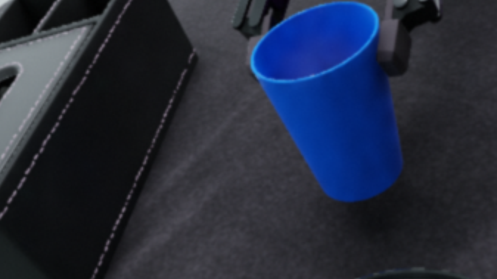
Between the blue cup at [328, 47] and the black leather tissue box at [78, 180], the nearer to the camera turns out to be the blue cup.
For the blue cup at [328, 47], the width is 5.3 cm.
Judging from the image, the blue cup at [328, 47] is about 9.4 cm long.
